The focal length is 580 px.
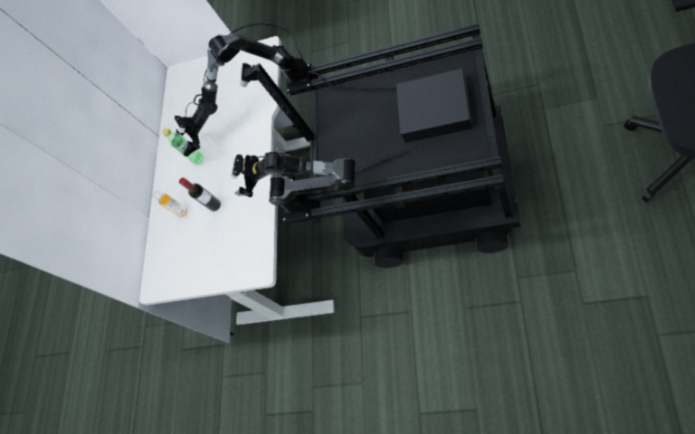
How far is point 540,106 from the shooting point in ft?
9.591

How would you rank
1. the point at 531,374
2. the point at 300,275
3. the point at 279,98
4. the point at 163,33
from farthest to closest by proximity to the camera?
the point at 300,275, the point at 163,33, the point at 531,374, the point at 279,98

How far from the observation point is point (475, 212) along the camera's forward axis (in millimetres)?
2555

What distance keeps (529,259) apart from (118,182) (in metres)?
1.809

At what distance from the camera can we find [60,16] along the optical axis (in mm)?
2222

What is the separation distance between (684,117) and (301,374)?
1960 millimetres

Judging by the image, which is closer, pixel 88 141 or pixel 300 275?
pixel 88 141

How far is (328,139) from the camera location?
236.3 centimetres

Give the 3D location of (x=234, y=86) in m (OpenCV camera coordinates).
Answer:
(-0.510, -0.592, 2.647)

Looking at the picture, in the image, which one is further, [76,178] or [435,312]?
[435,312]

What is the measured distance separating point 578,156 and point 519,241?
500mm

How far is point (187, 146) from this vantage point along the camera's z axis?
2.386 metres

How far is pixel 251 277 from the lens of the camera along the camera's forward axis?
2228mm

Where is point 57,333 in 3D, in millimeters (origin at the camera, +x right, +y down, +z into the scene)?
(-1697, 681, 3421)

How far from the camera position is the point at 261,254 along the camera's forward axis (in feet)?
7.390

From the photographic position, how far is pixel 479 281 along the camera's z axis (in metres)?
2.688

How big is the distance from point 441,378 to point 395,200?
929 mm
